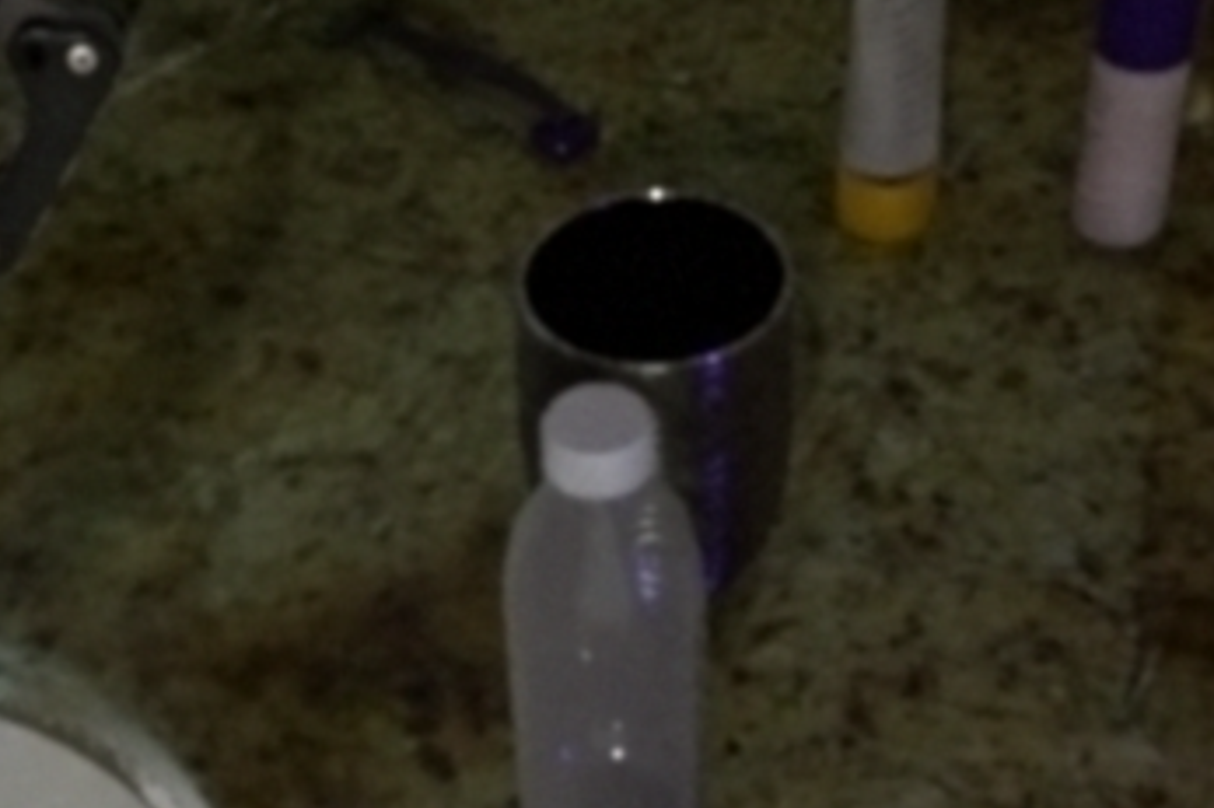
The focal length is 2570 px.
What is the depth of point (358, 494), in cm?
85.1
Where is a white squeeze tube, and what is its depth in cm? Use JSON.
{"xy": [886, 138], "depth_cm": 86.6}
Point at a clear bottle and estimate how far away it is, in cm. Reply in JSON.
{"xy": [634, 746], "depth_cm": 68.7}
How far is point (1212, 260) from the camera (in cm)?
87.4
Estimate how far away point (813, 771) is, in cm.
75.2
